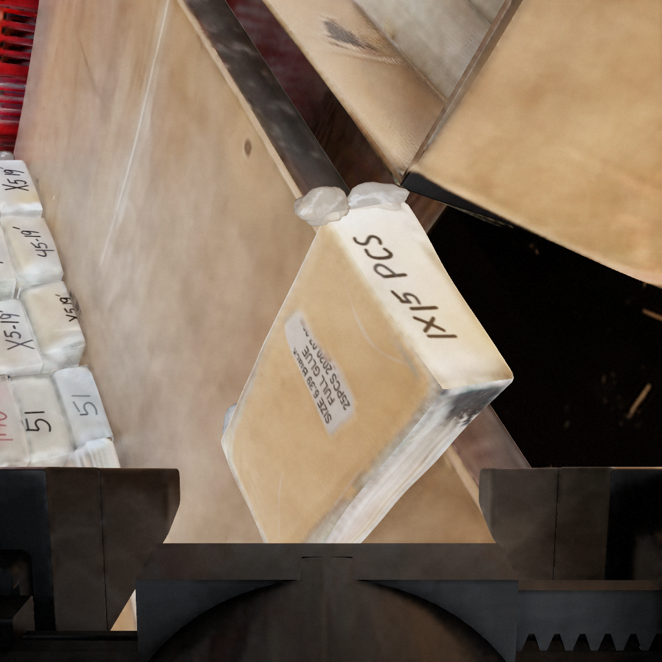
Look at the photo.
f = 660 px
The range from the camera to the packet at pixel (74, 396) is 25.4 inches.
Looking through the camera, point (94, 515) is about 5.4 inches away.
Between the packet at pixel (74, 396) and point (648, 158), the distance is 21.2 inches.
